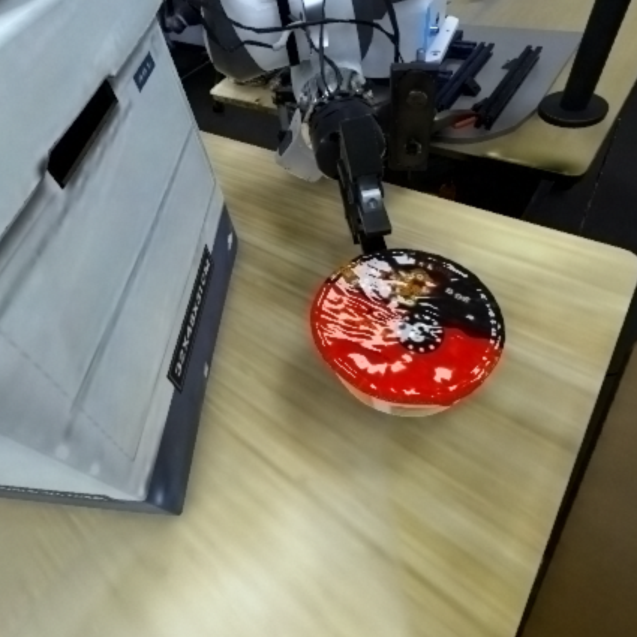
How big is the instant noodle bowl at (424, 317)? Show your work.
True span: about 14.0 cm
Edge pixels: (353, 258), (464, 397)
Apparent span = sqrt((464 - 353)^2 + (397 - 258)^2) = 178 px
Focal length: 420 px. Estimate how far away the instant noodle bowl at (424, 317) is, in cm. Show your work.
Distance = focal length * true span / apparent span = 420 * 14.0 / 178 = 33.0 cm
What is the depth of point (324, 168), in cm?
45.4
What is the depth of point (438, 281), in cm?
34.1
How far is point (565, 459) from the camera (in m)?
0.311
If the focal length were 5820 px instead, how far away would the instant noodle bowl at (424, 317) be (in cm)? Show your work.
Distance = focal length * true span / apparent span = 5820 * 14.0 / 178 = 457.8 cm
